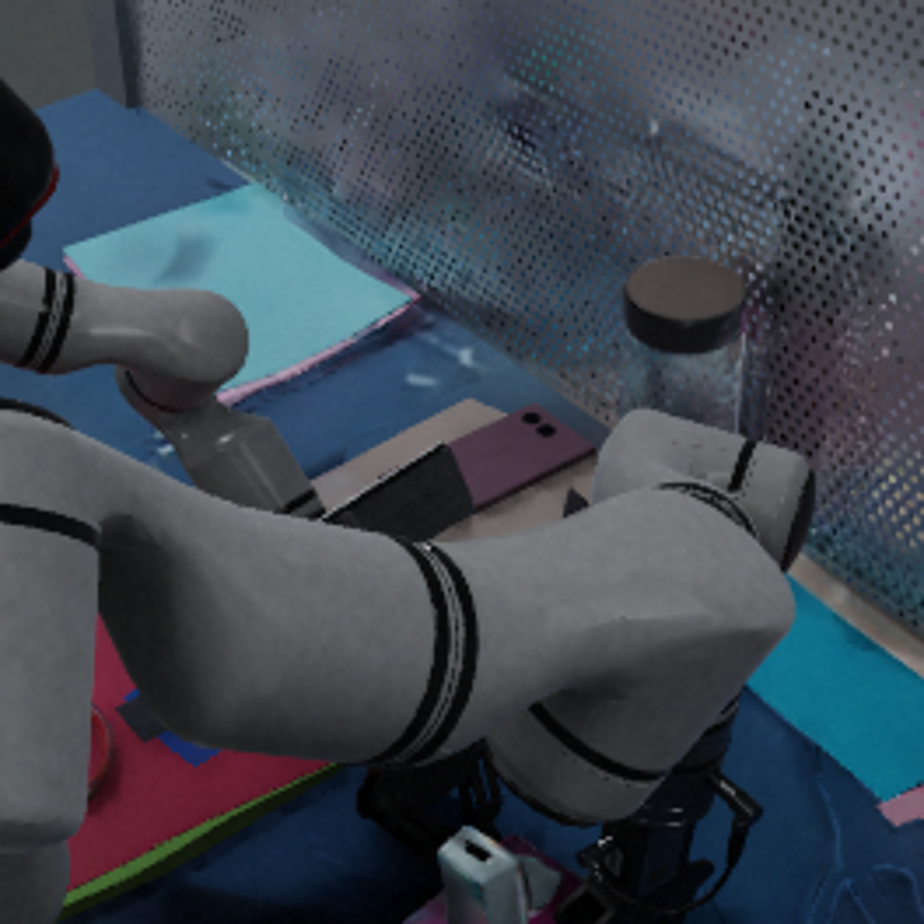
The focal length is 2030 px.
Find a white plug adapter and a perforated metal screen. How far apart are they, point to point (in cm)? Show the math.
White plug adapter: pixel (502, 908), depth ≈ 105.2 cm
Perforated metal screen: pixel (292, 29), depth ≈ 167.9 cm
Difference in the image plane ≈ 55.4 cm
Depth difference = 167.9 - 105.2 = 62.7 cm
Distance = √(difference in the image plane² + depth difference²) = √(55.4² + 62.7²) = 83.7 cm
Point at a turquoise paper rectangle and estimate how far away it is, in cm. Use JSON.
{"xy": [813, 677], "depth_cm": 126.7}
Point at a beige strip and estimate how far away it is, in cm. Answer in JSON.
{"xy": [803, 572], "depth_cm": 134.7}
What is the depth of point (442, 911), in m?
1.091
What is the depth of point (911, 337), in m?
1.206
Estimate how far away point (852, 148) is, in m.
1.193
